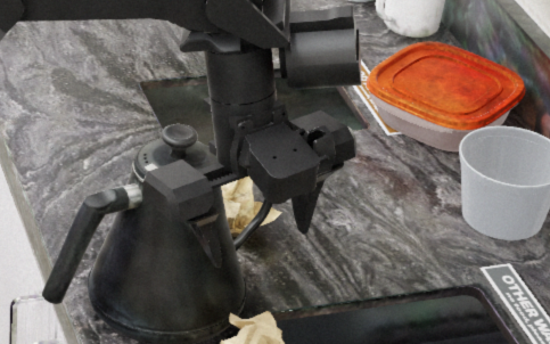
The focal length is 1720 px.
- the red lidded food container at (x=421, y=134) distance from viewpoint: 6.4 feet
- the translucent plastic tub at (x=498, y=177) depth from viewpoint: 6.2 feet
- the spot at (x=18, y=221) camera range: 6.2 feet
- the spot at (x=438, y=14) z-depth: 7.1 feet
- the spot at (x=63, y=39) depth value: 6.8 feet
- distant one of the spot at (x=157, y=175), the spot at (x=415, y=9): the spot at (x=415, y=9)
- the translucent plastic tub at (x=498, y=177) ↔ the red lidded food container at (x=421, y=134) distance: 0.4 feet
- distance the spot at (x=157, y=175) to the spot at (x=415, y=9): 2.5 feet
